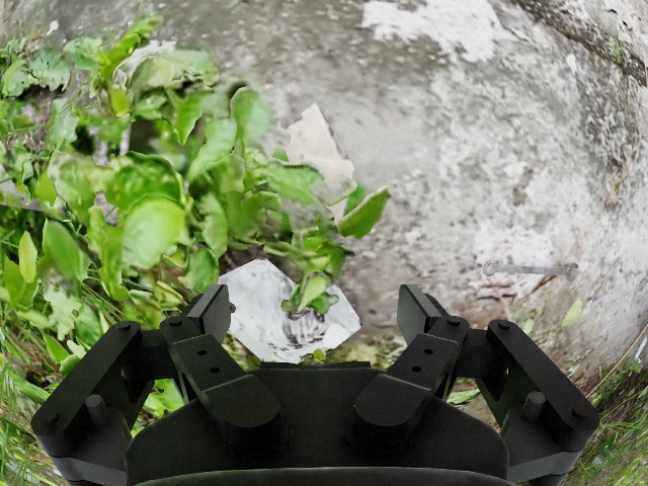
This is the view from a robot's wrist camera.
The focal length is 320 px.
- Is the green weeds at pixel (x=74, y=252) nearer than 10 cm to the camera or not?
- no
- Is the silver combination wrench at pixel (x=520, y=268) nearer than 19 cm to the camera or not?
- no
- Is the point at (x=430, y=360) nearer than 10 cm to the camera or not?
- yes
